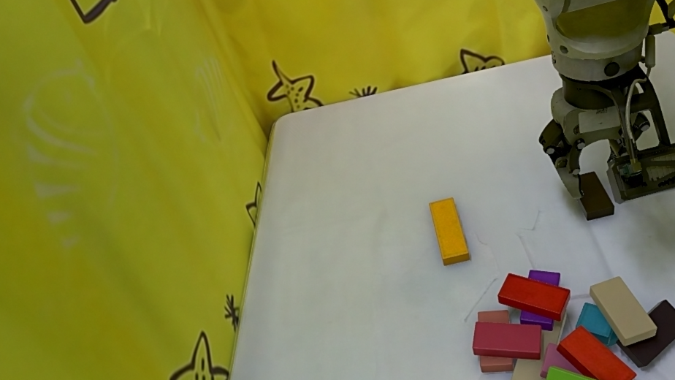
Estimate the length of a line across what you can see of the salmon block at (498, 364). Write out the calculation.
Actual size: about 2.9 cm
Opposite edges: (480, 364), (512, 364)
Size in pixels = 512 - 480 = 32 px
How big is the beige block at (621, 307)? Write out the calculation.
Actual size: about 6.0 cm
Opposite edges: (603, 281), (642, 339)
Size in pixels = sqrt((642 - 603)^2 + (339 - 281)^2) = 70 px
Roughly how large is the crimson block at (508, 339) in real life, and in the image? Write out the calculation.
Actual size: about 6.0 cm
Opposite edges: (473, 337), (541, 342)
Size in pixels = sqrt((541 - 473)^2 + (342 - 337)^2) = 68 px
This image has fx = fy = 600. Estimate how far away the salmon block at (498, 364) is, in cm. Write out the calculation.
Distance from the camera = focal length * actual size / size in pixels = 600 * 2.9 / 32 = 54.4 cm
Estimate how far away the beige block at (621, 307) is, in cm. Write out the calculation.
Distance from the camera = focal length * actual size / size in pixels = 600 * 6.0 / 70 = 51.4 cm
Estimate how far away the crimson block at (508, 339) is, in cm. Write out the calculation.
Distance from the camera = focal length * actual size / size in pixels = 600 * 6.0 / 68 = 52.9 cm
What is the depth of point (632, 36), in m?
0.484
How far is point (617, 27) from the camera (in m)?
0.495
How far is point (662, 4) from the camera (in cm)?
51.9
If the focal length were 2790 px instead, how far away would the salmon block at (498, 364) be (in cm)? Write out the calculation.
Distance from the camera = focal length * actual size / size in pixels = 2790 * 2.9 / 32 = 252.8 cm
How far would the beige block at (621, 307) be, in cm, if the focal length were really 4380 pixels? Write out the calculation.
Distance from the camera = focal length * actual size / size in pixels = 4380 * 6.0 / 70 = 375.4 cm
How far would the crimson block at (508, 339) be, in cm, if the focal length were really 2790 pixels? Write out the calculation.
Distance from the camera = focal length * actual size / size in pixels = 2790 * 6.0 / 68 = 246.2 cm
